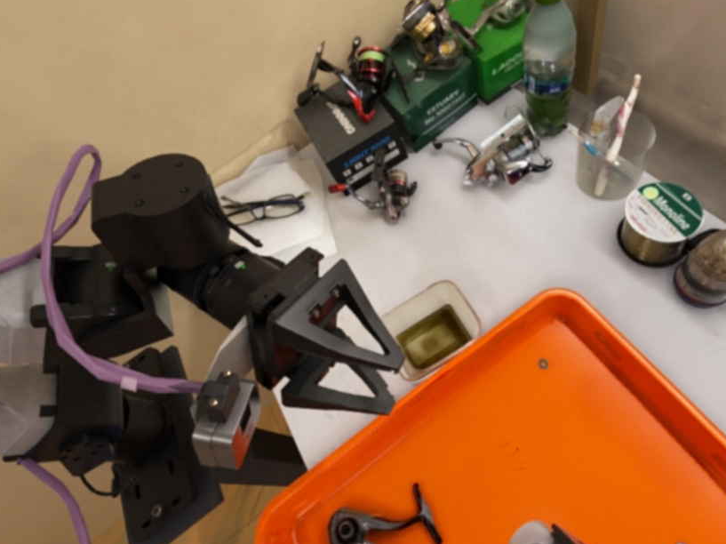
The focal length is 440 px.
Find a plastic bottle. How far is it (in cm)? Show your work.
Location: (542, 88)
Edges: (524, 68), (574, 68)
Size in pixels = 574 - 524 = 50 px
True size ≈ 6.0 cm
Depth = focal length * true size / size in pixels = 440 * 6.0 / 50 = 52.8 cm
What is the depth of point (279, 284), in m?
0.287
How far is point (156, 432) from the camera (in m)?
0.475
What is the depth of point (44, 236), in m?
0.254
